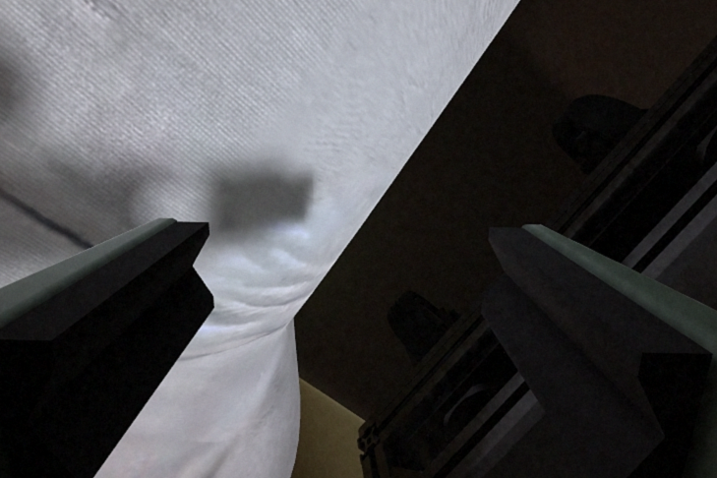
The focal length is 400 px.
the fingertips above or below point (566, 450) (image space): above
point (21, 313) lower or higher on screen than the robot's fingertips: lower
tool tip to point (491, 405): 0.26 m
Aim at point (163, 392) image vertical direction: down
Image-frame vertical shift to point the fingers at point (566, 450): down
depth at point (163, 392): 0.18 m
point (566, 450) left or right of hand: right
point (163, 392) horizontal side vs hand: left
